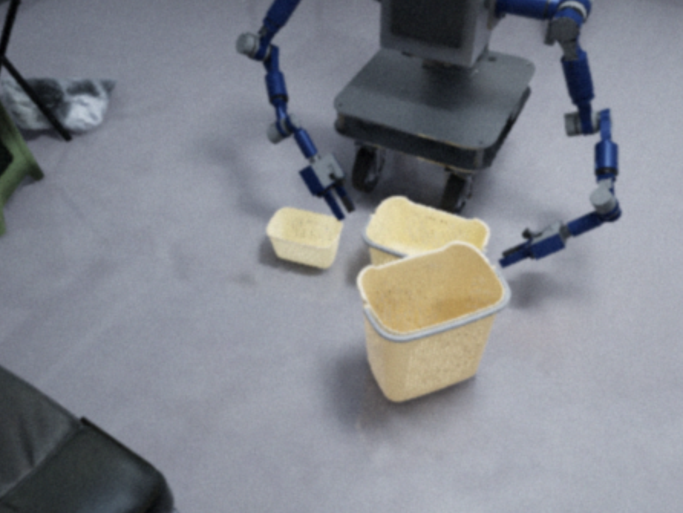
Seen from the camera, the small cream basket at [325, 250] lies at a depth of 1.98 m.
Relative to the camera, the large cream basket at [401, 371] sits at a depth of 1.61 m.
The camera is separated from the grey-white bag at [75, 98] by 2.61 m.
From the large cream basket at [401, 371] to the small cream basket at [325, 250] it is 0.51 m.
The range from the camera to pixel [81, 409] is 1.74 m.
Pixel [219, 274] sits 2.07 m from the camera.
